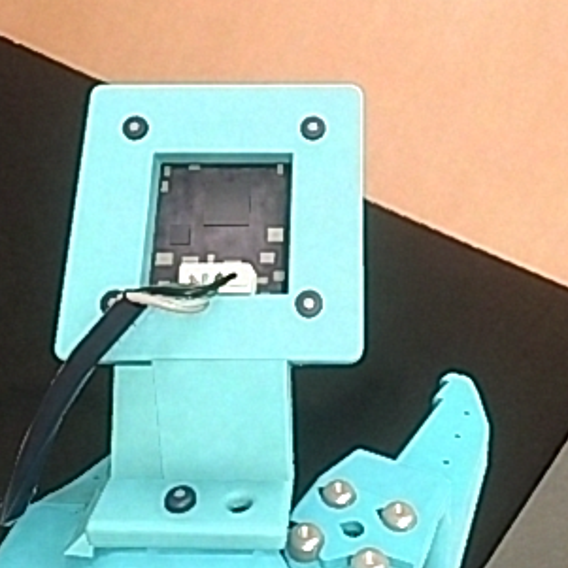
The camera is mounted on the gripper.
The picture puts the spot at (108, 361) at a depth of 10 cm.
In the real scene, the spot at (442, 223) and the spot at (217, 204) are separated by 14 cm, point to point.
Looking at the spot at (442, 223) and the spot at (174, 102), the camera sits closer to the spot at (174, 102).
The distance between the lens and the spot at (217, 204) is 11 cm.
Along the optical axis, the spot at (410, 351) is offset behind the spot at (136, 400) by 15 cm.
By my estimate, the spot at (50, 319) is 25 cm from the camera.
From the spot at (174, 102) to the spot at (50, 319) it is 17 cm.
